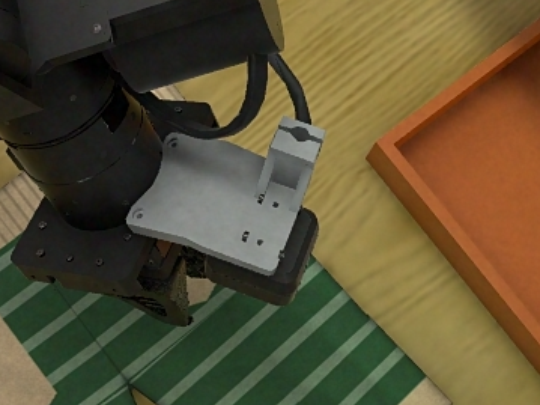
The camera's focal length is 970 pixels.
> Of the two, the surface at x=285, y=235 and the surface at x=447, y=328, which one is farther back?
the surface at x=447, y=328
> Find the distance between the surface at x=534, y=297 and the surface at x=507, y=131. Measure in m. Roughly is fine.
0.11 meters
> Not the pixel distance, the real one: how far is the surface at x=38, y=154 from the surface at x=285, y=235, in m? Roughly is fine.
0.11 meters
> Nearer to camera: the surface at x=276, y=404, or the surface at x=38, y=154?
the surface at x=38, y=154
> Estimate how far from the lens the surface at x=507, y=131 is. Measure in m. Roughly is fine.
0.67 meters
> please estimate depth for the surface at x=432, y=32
Measure in m. Roughly is fine.
0.68 meters
> Next, the distance between the surface at x=447, y=328 and the surface at x=432, y=32. Measure in m. Roughly is fine.
0.21 meters
